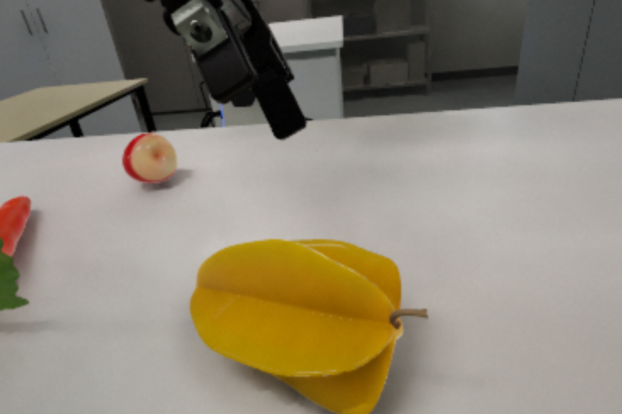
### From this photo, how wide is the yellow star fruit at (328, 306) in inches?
4.2 inches

